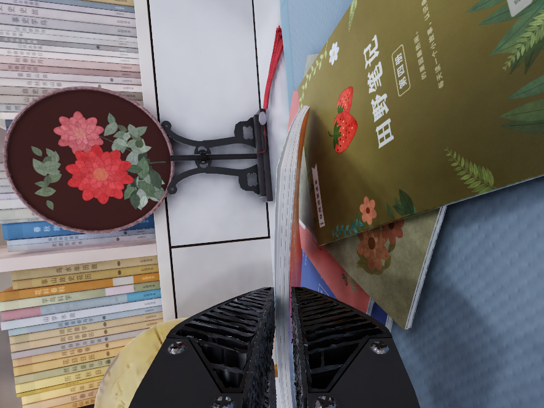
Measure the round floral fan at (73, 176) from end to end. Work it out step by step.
Actual size ≈ 21.3 cm
Endpoints: (40, 217), (137, 102)
Size in pixels = √((137 - 40)² + (217 - 102)²) = 150 px
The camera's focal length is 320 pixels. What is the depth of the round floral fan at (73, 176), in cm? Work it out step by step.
Distance from the camera = focal length × actual size / size in pixels = 320 × 21.3 / 150 = 45.4 cm
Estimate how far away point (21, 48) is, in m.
0.489
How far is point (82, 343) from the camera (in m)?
0.539
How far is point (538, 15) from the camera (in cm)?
12.5
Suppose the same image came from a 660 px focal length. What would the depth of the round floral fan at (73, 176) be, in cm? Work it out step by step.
Distance from the camera = focal length × actual size / size in pixels = 660 × 21.3 / 150 = 93.7 cm
